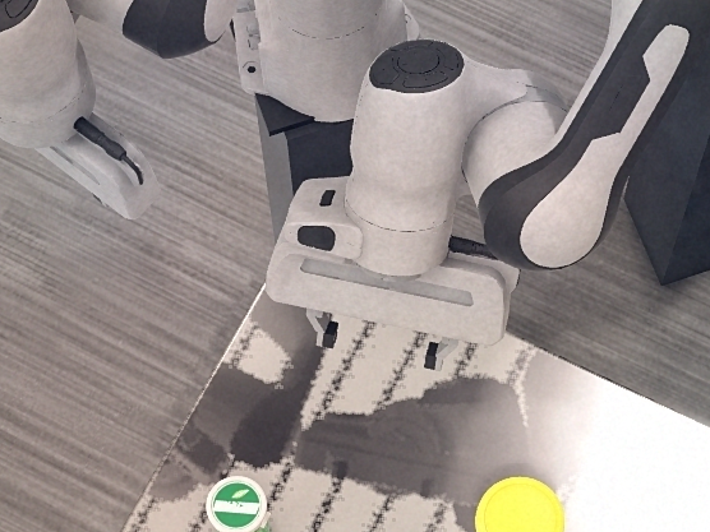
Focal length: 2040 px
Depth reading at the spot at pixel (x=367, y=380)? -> Approximately 1.91 meters.
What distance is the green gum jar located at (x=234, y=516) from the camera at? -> It's 1.77 meters away.
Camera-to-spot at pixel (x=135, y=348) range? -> It's 2.78 meters away.
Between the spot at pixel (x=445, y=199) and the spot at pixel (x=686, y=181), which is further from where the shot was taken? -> The spot at pixel (x=686, y=181) is farther.
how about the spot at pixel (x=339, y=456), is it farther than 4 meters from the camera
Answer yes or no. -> no
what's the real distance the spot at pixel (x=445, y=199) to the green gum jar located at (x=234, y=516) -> Best guess: 0.37 meters.
